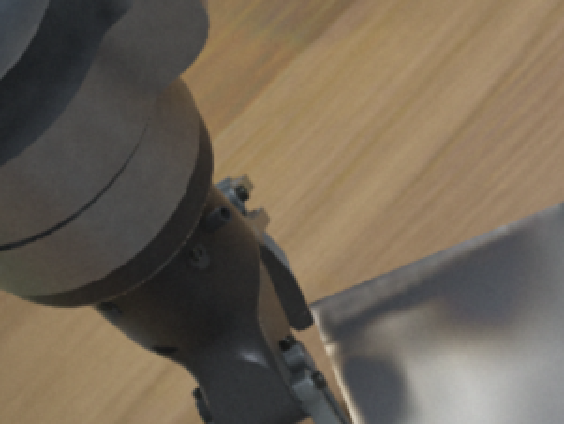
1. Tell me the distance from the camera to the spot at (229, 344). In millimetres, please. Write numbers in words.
four hundred fifty-eight millimetres
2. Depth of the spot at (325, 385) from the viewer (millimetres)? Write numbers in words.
four hundred sixty-two millimetres
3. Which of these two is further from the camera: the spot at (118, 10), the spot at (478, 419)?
the spot at (478, 419)
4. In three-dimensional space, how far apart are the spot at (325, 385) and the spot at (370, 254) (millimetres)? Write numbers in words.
three hundred eleven millimetres
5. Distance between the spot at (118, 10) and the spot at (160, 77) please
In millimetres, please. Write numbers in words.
twenty-three millimetres
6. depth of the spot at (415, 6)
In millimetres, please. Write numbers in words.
eight hundred thirty-three millimetres
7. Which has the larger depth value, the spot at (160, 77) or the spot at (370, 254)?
the spot at (370, 254)
